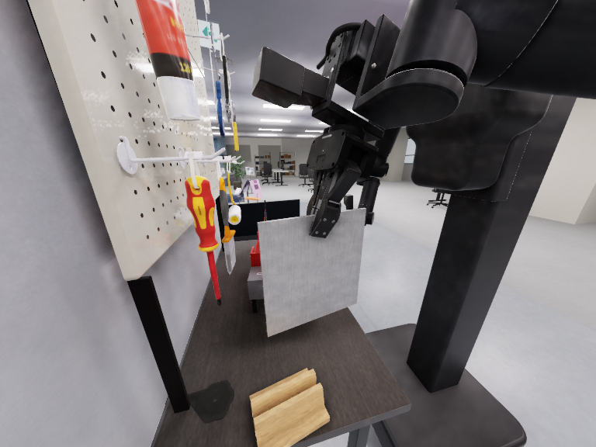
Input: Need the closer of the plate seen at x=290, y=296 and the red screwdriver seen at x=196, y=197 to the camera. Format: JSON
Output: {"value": "red screwdriver"}
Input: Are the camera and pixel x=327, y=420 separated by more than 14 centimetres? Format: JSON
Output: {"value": true}
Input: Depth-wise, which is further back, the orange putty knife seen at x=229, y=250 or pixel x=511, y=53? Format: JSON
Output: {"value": "orange putty knife seen at x=229, y=250"}
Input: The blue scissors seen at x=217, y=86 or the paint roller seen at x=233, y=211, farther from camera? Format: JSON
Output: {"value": "paint roller"}
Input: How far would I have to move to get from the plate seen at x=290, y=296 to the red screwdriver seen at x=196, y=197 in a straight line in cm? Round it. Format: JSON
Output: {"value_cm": 19}
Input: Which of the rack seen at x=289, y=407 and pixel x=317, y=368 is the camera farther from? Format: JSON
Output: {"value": "pixel x=317, y=368"}
